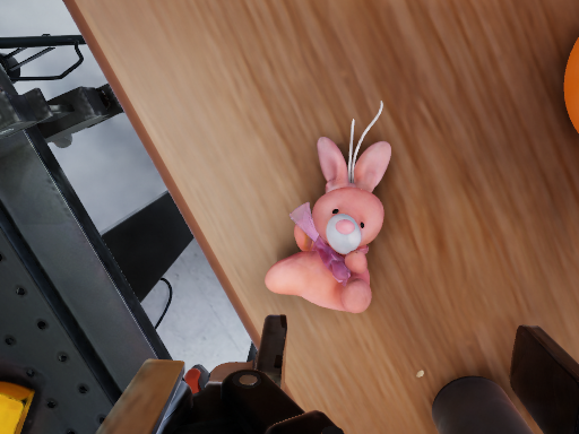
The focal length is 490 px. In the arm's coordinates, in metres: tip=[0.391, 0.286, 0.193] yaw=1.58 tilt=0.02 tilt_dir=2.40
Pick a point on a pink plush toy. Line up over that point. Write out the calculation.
Pink plush toy: at (312, 272)
Spot straight below the gripper: (362, 252)
Gap right in the image ≈ -0.027 m
Gap up in the image ≈ -0.003 m
Image right, in the arm's axes = (cos(yaw), sin(yaw)) = (cos(1.58), sin(1.58)) = (-0.009, 1.000)
Image up, in the arm's axes = (-sin(yaw), cos(yaw)) = (-1.000, -0.009)
Move = gap right · image right + gap up · image up = -0.027 · (-0.009, 1.000) + (-0.003) · (-1.000, -0.009) = (0.003, -0.027) m
New position = tip + move = (0.391, 0.286) + (0.003, -0.027) = (0.394, 0.259) m
Length of the move = √(0.003² + (-0.027)²) = 0.027 m
Already lined up (within 0.02 m)? 0.027 ≥ 0.02, so no
